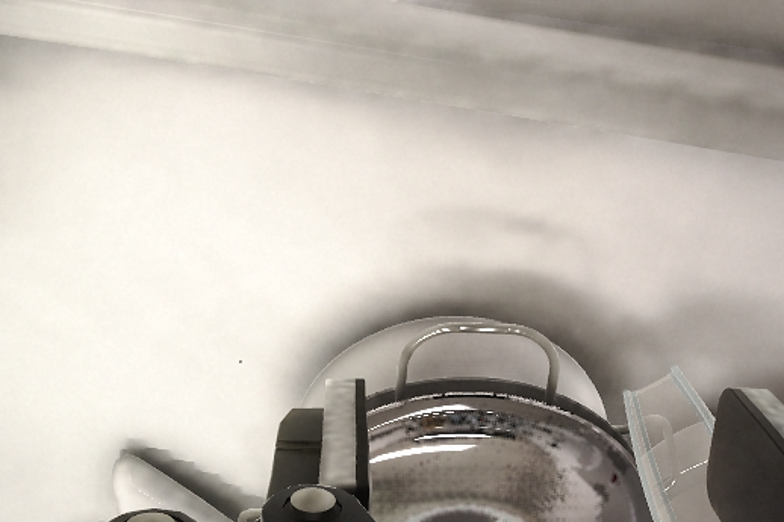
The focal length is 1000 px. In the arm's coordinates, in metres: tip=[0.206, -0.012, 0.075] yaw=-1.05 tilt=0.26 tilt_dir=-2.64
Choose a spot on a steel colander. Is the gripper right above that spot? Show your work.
Steel colander: at (398, 392)
Going straight down, the gripper lands at: (480, 174)
Offset right in the image ≈ -0.020 m
Offset up in the image ≈ -0.036 m
Image right, in the arm's axes = (cos(yaw), sin(yaw)) = (cos(-1.05), sin(-1.05)) = (0.498, -0.867)
Image up, in the arm's axes = (-sin(yaw), cos(yaw)) = (0.867, 0.498)
Move = offset right × image right + offset up × image up = -0.020 × (0.498, -0.867) + (-0.036) × (0.867, 0.498) = (-0.041, -0.001) m
Goal = tip + move = (0.206, -0.012) + (-0.041, -0.001) = (0.165, -0.013) m
Length of the move = √((-0.041)² + (-0.001)²) = 0.041 m
Lined up (within 0.02 m)? 0.041 ≥ 0.02, so no
